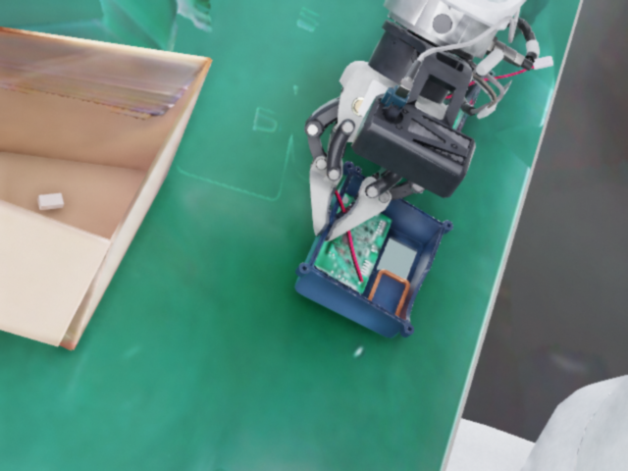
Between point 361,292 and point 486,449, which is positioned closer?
point 361,292

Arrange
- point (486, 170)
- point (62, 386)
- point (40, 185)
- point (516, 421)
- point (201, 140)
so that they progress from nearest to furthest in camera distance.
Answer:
point (62, 386) < point (40, 185) < point (201, 140) < point (486, 170) < point (516, 421)

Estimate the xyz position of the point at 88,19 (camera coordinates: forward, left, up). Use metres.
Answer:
(1.021, 0.167, 0.161)

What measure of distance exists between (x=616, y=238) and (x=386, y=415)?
1.252 meters

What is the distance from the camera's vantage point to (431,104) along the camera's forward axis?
2.963 ft

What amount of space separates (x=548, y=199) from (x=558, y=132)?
0.132 metres

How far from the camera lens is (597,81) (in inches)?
88.99

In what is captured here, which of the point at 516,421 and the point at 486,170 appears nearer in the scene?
the point at 486,170

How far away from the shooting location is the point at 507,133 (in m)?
1.095

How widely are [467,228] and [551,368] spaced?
97.9 centimetres

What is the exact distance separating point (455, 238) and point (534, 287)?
102.3 centimetres

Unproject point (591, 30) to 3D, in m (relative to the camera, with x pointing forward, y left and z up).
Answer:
(2.310, -0.466, 0.344)

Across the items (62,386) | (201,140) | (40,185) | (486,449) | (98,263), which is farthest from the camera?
(486,449)

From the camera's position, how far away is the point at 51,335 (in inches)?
30.78

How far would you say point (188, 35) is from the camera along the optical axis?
104.3 cm

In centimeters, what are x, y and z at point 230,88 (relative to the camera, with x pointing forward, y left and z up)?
(103.2, 6.3, 11.0)

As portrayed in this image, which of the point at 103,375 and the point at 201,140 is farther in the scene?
the point at 201,140

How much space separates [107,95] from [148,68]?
3.8 centimetres

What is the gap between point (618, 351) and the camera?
2023mm

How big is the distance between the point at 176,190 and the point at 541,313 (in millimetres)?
1131

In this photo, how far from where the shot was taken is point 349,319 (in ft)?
3.187

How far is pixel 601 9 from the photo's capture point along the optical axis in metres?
2.341

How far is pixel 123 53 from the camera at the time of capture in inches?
33.56
